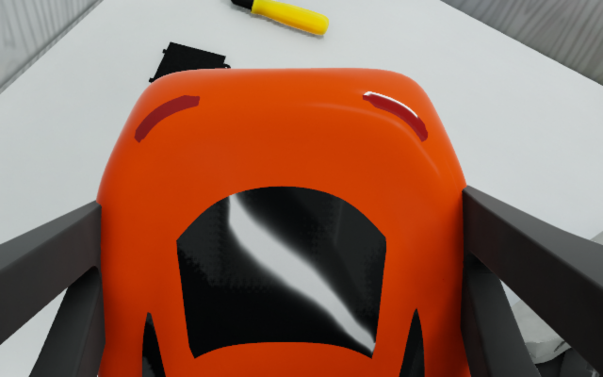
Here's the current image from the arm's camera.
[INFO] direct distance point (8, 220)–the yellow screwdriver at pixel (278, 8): 0.30 m.
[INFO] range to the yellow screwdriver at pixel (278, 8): 0.53 m.
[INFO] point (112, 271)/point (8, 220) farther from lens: Point (8, 220).
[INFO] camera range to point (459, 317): 0.11 m.
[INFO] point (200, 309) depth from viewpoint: 0.11 m.
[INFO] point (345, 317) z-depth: 0.11 m.
